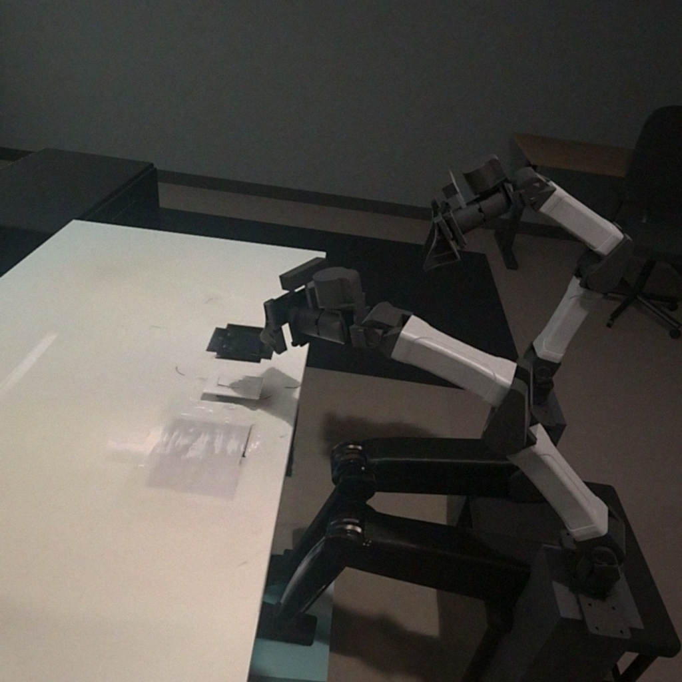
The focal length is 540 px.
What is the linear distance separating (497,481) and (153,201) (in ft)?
6.375

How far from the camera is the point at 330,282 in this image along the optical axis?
83.5 centimetres

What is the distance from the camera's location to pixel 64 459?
0.920 meters

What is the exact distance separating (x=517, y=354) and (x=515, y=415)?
6.710 feet

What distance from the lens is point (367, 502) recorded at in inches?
73.44

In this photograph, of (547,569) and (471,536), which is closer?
(547,569)

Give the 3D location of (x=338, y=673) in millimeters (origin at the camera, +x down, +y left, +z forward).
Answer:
(863, 6, 1399)

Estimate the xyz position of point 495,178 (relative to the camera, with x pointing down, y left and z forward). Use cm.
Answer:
(-31.6, -30.1, 105.1)

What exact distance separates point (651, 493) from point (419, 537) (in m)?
1.402

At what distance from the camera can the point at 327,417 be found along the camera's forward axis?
2.196m

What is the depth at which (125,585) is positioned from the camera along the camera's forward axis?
2.468 feet

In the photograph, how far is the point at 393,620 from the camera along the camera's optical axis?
1.532 m

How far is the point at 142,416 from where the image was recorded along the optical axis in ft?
3.366

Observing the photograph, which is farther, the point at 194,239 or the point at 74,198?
the point at 74,198

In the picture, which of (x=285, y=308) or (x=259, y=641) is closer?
(x=285, y=308)

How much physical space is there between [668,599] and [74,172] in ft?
8.708

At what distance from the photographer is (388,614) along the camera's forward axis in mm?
1545
